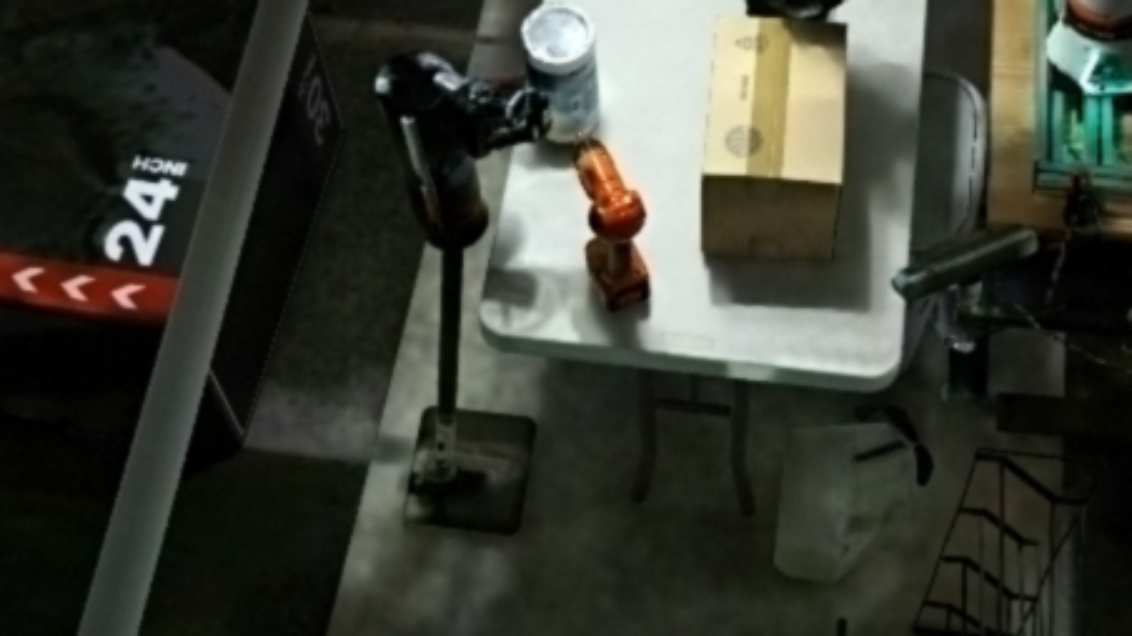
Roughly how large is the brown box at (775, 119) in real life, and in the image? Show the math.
Actual size: about 34.6 cm
Edge pixels: (766, 257), (782, 18)
Apparent size = sqrt((782 - 766)^2 + (257 - 18)^2) = 240 px
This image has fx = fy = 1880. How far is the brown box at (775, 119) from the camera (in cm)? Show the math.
Depth = focal length * actual size / apparent size = 1880 * 34.6 / 240 = 271.0 cm
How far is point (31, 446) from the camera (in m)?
3.606
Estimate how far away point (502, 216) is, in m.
2.806
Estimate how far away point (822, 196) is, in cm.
257.9
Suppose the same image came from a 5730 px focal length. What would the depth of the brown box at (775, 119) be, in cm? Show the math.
Depth = focal length * actual size / apparent size = 5730 * 34.6 / 240 = 826.1 cm
